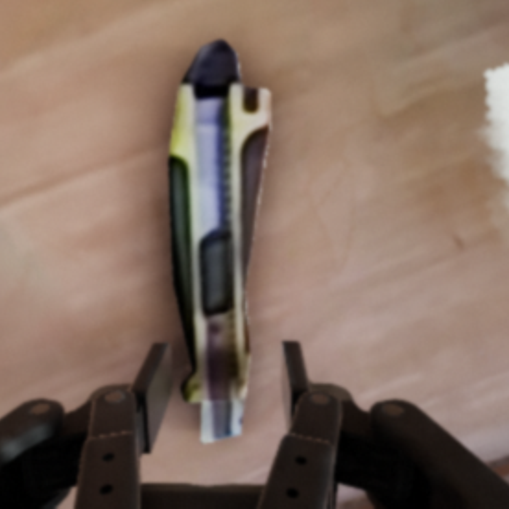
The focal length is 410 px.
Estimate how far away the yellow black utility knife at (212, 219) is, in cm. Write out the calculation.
Physical size ≈ 13.6 cm
Endpoints: (196, 401), (228, 42)
Size in the image = √((228 - 196)² + (401 - 42)²) = 360 px
Distance = focal length × physical size / size in the image = 410 × 13.6 / 360 = 15.5 cm
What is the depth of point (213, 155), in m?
0.14
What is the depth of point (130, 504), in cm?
7.5
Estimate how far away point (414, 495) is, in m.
0.11
